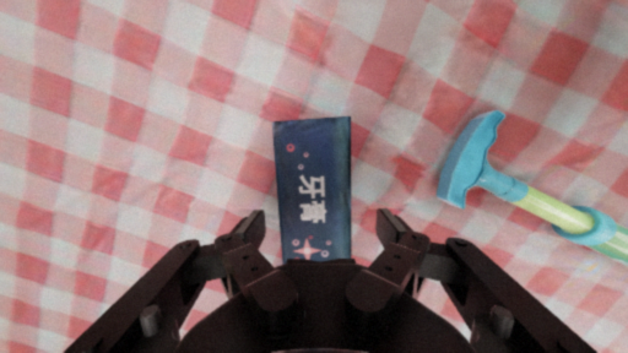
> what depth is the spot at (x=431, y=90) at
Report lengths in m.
0.151 meters
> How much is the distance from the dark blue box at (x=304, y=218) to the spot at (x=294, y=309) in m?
0.081 meters
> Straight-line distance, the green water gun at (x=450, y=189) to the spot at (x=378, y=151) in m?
0.060 meters
